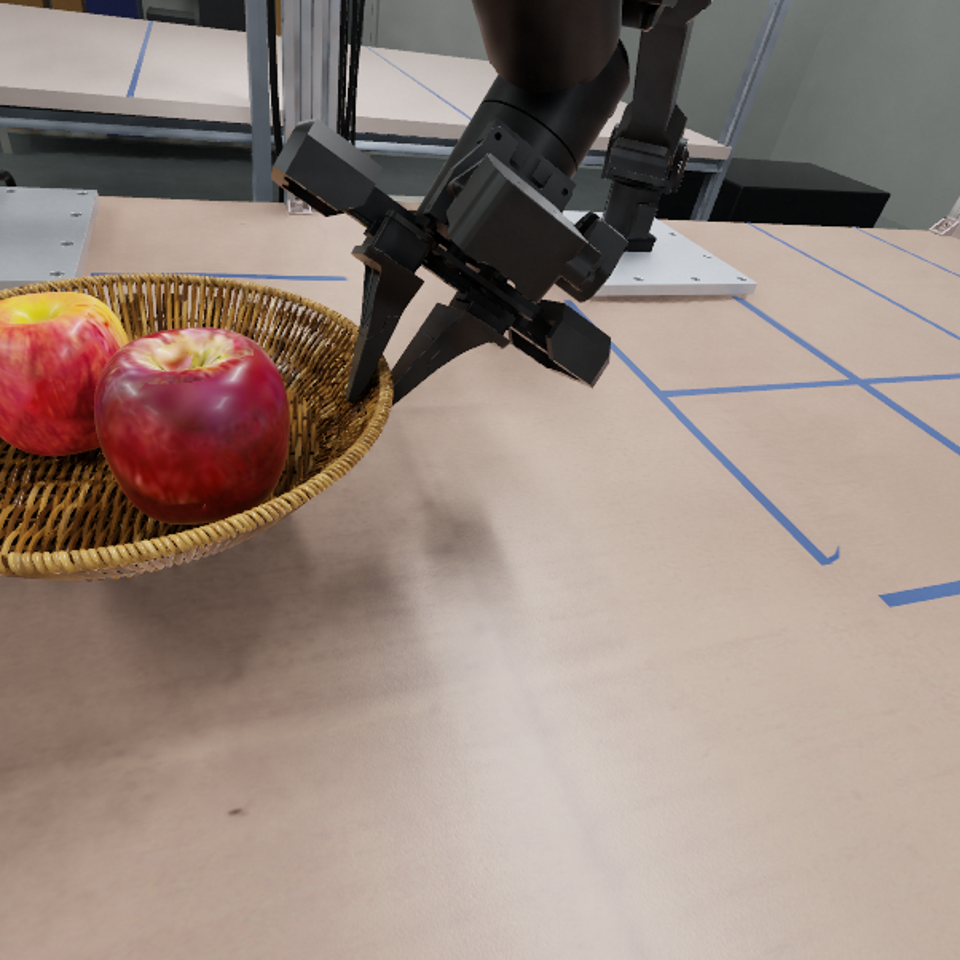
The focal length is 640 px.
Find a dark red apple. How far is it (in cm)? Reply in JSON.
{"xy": [192, 405], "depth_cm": 23.4}
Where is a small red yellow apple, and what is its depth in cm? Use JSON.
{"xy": [5, 364], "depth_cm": 26.4}
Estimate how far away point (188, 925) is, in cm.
22.3
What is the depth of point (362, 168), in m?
0.273
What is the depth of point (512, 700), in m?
0.309
